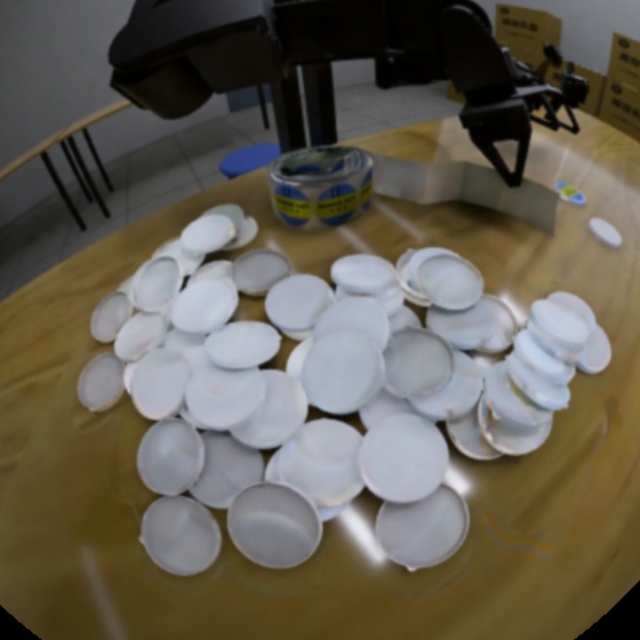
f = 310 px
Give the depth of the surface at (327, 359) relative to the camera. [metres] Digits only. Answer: 0.197
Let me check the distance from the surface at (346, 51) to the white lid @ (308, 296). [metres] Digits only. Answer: 0.230
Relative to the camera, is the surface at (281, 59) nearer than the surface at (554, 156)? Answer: Yep.
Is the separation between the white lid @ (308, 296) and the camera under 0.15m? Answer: Nope.
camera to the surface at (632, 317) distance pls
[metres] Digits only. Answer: 0.201
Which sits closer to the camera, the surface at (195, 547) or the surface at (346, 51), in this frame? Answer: surface at (195, 547)
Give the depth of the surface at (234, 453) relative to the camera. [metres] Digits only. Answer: 0.178
